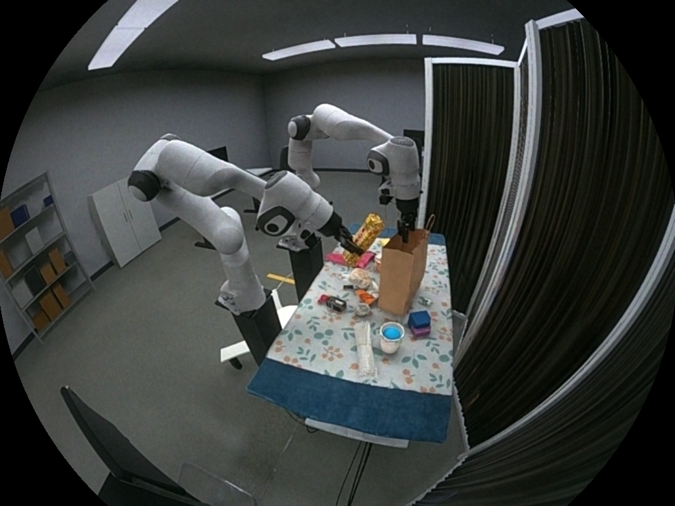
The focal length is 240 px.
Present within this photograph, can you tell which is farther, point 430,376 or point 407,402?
point 430,376

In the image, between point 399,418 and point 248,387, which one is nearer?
point 399,418

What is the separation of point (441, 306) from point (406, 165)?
0.560 m

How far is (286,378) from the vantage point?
2.059ft

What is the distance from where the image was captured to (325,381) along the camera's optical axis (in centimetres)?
61.8

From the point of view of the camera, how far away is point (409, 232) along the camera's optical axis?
34.22 inches

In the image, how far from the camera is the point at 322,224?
24.32 inches

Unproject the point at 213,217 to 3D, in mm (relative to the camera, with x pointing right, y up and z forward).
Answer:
(-379, 108, 648)

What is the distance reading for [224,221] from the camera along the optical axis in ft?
2.162

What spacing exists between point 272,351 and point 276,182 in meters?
0.531

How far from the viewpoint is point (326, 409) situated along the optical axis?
0.541 m

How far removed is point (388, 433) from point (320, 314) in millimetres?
494

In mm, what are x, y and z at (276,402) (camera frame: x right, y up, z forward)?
(-172, -422, 558)

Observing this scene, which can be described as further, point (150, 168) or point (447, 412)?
point (447, 412)

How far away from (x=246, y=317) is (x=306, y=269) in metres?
0.531

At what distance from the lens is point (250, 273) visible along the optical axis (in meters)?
0.827

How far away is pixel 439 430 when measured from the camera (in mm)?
452

